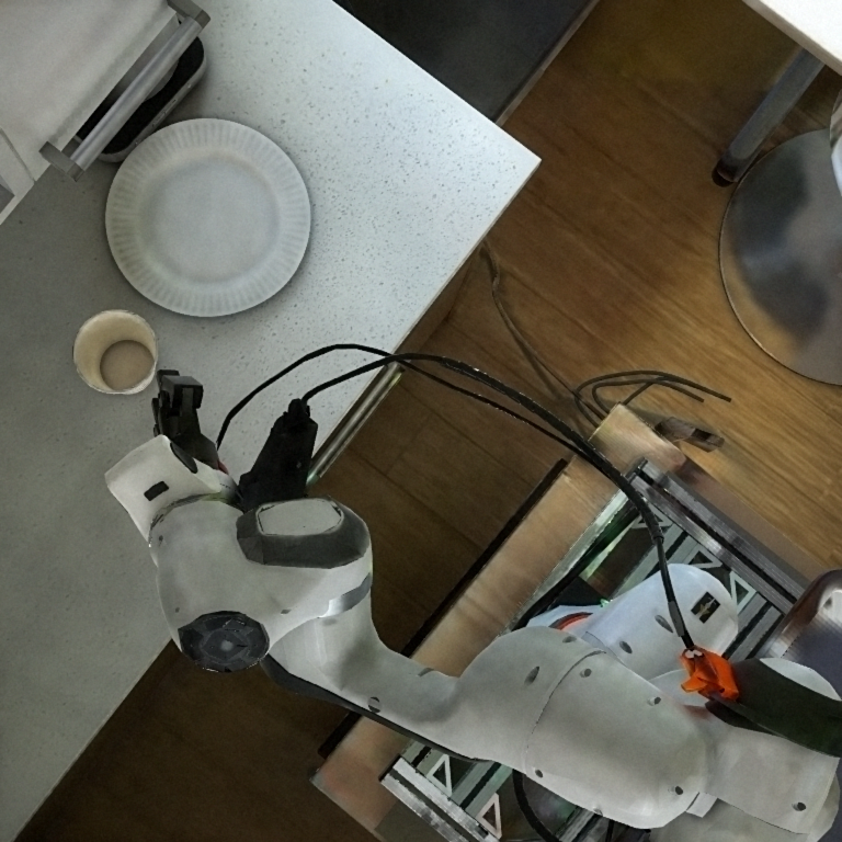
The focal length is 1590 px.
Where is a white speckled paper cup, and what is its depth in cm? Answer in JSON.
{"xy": [106, 344], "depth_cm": 175.5}
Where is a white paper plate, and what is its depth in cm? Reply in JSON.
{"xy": [192, 188], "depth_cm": 179.7}
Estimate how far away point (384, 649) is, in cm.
136.4
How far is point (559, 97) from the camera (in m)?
2.790
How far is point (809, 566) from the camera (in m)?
1.950
